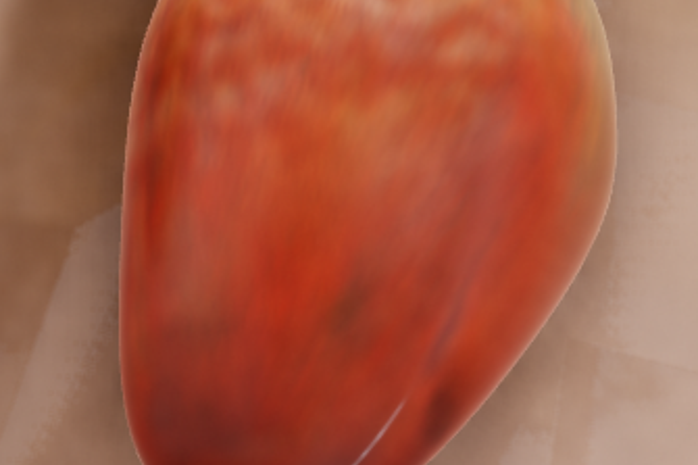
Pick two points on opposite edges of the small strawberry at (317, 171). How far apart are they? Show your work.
Real size ≈ 4.8 cm
Edge pixels: (135, 74), (560, 301)
Size in pixels = √((560 − 135)² + (301 − 74)²) = 482 px
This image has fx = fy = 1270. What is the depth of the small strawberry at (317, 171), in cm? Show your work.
Depth = focal length × real size ÷ size in pixels = 1270 × 4.8 ÷ 482 = 12.6 cm
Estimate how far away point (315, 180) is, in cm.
11.8
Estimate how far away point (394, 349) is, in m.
0.113
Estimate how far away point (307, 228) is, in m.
0.117
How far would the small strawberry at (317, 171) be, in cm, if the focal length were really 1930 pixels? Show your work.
Depth = focal length × real size ÷ size in pixels = 1930 × 4.8 ÷ 482 = 19.2 cm
